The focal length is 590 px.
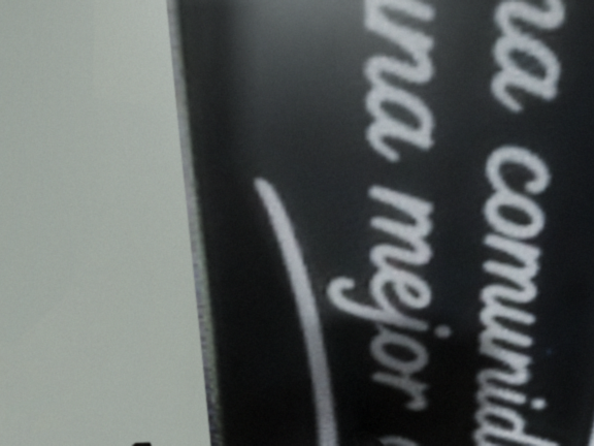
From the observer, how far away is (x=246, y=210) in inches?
3.35

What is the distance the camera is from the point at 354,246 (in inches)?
3.49

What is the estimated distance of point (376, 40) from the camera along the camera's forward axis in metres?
0.077

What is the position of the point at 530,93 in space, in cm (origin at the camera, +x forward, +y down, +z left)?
(8.1, -1.8, -3.2)

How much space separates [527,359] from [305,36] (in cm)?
6.4

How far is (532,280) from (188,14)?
0.065 m

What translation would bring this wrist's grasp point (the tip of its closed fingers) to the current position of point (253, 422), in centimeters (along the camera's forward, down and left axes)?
(-0.2, -0.8, 0.0)

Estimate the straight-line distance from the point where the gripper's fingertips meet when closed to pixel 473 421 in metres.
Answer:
0.039

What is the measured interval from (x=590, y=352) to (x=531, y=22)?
0.056 m

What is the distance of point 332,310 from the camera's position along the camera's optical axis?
93 millimetres

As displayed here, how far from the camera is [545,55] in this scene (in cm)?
8.0

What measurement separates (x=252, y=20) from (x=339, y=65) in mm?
13

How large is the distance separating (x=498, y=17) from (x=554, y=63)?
1.0cm

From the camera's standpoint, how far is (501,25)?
7.8cm

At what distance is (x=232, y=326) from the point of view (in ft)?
0.304

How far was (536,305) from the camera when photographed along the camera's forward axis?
9.5 centimetres

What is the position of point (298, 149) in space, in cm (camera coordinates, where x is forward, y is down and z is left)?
(8.2, -1.0, 0.0)

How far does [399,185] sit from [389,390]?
0.037 metres

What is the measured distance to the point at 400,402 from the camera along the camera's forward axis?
0.101 m

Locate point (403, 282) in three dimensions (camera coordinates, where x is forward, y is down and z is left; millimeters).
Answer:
(92, 9, -17)

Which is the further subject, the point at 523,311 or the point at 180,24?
the point at 523,311
